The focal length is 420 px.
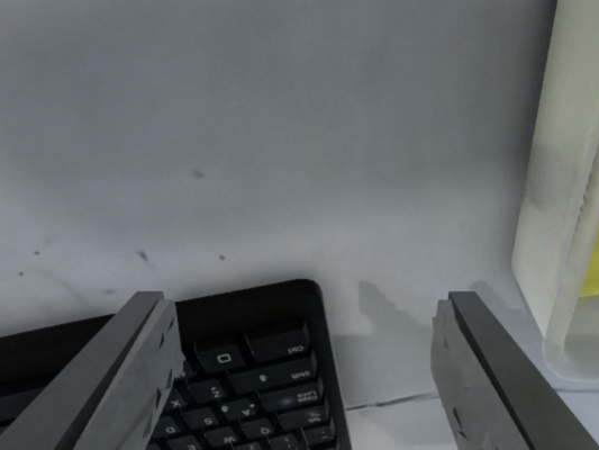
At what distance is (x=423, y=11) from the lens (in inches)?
5.22

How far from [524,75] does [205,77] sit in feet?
0.372

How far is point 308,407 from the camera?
211mm

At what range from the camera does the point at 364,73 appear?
0.466 ft

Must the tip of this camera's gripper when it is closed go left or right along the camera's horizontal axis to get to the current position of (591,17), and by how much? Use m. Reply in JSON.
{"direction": "right", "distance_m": 0.079}

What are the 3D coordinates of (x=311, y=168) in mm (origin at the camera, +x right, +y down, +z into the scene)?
(5, -22, 160)

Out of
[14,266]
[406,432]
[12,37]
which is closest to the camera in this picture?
[12,37]

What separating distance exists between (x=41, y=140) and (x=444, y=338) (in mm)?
145

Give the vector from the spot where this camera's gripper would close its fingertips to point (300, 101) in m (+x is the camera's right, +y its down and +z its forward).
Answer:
(-0.001, -0.062, 0.073)

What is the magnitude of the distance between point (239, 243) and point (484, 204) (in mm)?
108

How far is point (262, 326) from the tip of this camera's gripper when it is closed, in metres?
0.117

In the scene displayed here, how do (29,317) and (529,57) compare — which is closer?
(529,57)

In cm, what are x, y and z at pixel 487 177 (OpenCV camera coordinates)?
(7.9, -2.0, 17.0)

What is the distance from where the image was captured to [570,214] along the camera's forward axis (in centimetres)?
13.1

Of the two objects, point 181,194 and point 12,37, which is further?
point 181,194

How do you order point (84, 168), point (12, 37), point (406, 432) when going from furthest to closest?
point (406, 432) > point (84, 168) > point (12, 37)

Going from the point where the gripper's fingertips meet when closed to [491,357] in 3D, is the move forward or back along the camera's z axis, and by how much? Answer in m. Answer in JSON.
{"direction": "back", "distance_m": 0.019}

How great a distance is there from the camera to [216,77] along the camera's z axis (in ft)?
0.455

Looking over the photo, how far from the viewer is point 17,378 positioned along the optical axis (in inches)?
7.47

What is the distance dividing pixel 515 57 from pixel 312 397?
0.173 meters

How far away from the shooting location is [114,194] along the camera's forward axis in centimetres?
15.9

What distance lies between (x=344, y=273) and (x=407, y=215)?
4.0cm

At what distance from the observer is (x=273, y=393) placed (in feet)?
0.664

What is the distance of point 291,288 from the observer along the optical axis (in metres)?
0.182

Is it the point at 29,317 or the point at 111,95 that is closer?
the point at 111,95

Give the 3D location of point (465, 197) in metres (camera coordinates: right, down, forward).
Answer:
(0.072, -0.012, 0.175)

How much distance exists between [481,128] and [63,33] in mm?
145
